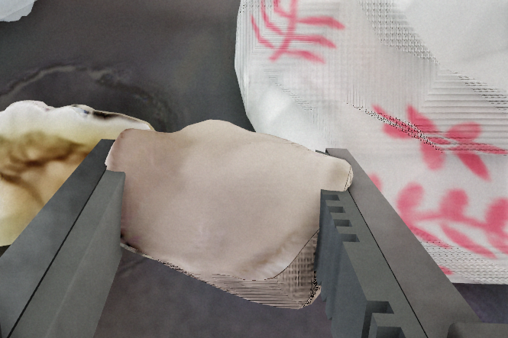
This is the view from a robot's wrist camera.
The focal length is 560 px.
**Question:** If I'm looking through this camera, how far away is the folded dumpling, in centimetres? Roughly is fine. Return JSON.
**Answer:** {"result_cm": 8}

**Question:** Not the length, the width: how wide is the folded dumpling, in centimetres? Roughly is fine. Return JSON.
**Answer:** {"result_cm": 3}

